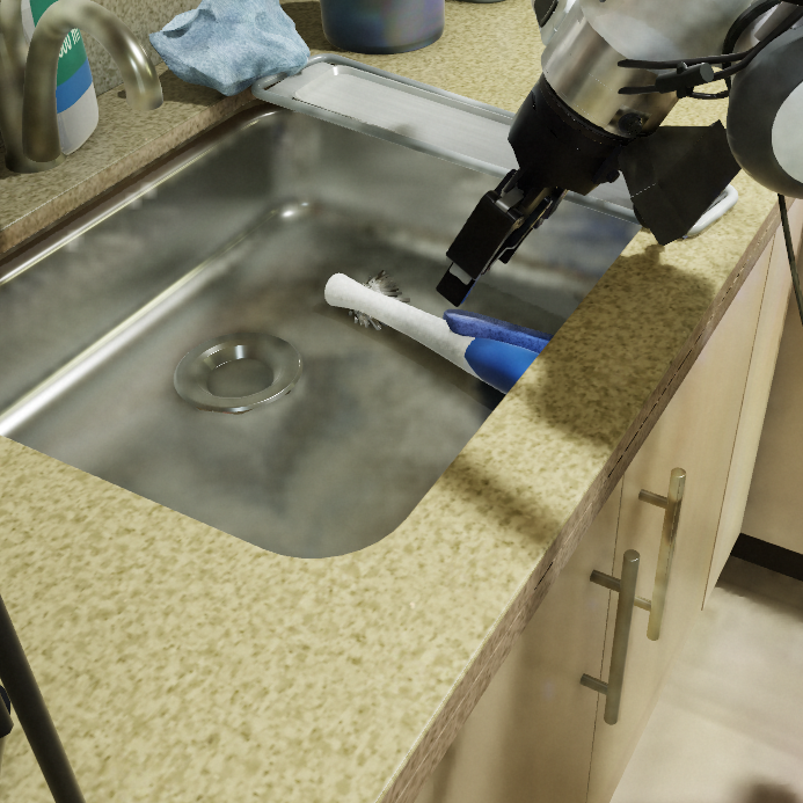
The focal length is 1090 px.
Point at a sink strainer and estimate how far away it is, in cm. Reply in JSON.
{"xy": [226, 379], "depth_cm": 97.6}
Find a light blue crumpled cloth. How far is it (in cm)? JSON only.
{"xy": [241, 21], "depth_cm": 103.7}
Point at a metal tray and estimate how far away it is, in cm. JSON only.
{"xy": [385, 96], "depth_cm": 103.6}
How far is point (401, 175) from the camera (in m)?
1.100
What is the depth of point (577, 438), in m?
0.654
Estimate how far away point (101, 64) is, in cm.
104.3
